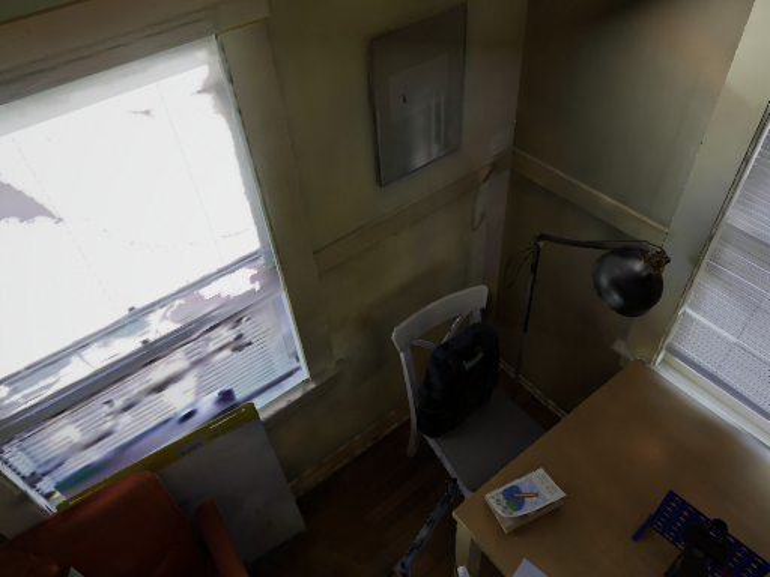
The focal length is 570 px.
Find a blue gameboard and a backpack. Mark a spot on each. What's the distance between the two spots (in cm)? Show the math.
Blue gameboard: at (688, 520), depth: about 146.0 cm
Backpack: at (460, 376), depth: about 195.4 cm
Gap across the image: about 59.5 cm
Depth gap = 195.4 - 146.0 = 49.4 cm
Distance = sqrt(gap across the image^2 + depth gap^2) = sqrt(59.5^2 + 49.4^2) = 77.3 cm
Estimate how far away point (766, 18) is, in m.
1.258
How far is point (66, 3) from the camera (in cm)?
103.2
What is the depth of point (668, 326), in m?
1.925
